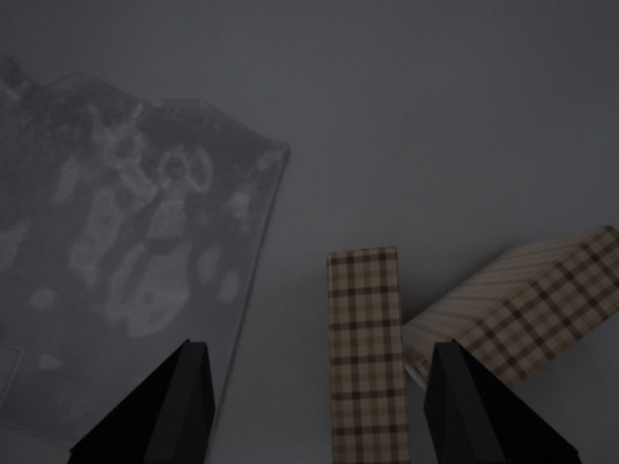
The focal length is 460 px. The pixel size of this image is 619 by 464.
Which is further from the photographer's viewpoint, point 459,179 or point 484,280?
point 459,179

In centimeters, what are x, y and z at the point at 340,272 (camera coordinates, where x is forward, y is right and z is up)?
(19.1, 1.3, -1.7)

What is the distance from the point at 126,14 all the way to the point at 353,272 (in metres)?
0.260

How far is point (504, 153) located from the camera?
0.308 metres

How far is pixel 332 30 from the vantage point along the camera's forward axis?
32.2 centimetres

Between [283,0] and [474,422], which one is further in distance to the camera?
[283,0]

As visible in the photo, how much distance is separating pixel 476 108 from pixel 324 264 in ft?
0.485

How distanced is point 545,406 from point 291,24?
0.299 meters

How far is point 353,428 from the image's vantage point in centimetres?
18.2

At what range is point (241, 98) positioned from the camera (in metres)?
0.313

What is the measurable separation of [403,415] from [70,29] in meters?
0.326

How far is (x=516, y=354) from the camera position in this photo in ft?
0.608

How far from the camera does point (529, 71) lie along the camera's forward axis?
1.040ft

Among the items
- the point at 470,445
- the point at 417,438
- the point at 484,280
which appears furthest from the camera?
the point at 417,438

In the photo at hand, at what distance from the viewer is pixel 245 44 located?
32.0cm

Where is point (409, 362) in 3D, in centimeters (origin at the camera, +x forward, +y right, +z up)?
(19.7, 4.3, -5.6)

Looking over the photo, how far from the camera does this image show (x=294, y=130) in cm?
31.0
